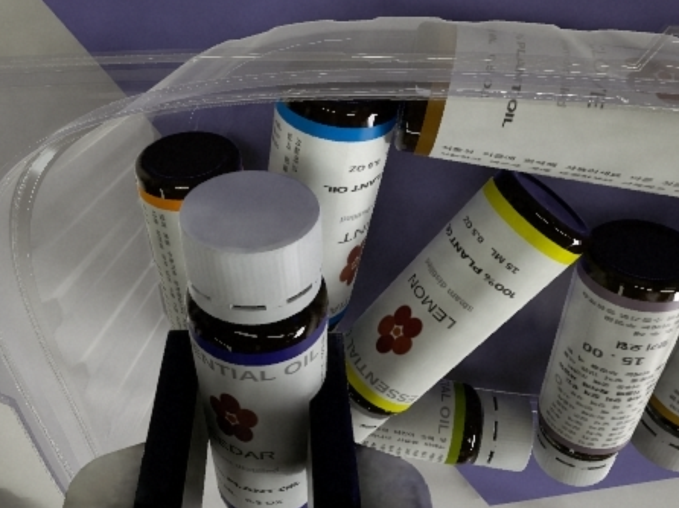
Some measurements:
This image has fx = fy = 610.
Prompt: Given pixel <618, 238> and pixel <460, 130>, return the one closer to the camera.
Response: pixel <460, 130>

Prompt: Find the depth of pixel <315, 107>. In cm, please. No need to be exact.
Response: 11

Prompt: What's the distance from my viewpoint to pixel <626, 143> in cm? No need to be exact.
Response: 11

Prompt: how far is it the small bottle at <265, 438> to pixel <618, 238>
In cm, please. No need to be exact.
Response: 9

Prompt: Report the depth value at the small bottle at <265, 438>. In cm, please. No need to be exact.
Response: 11

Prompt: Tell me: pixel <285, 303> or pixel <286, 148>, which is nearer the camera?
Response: pixel <285, 303>

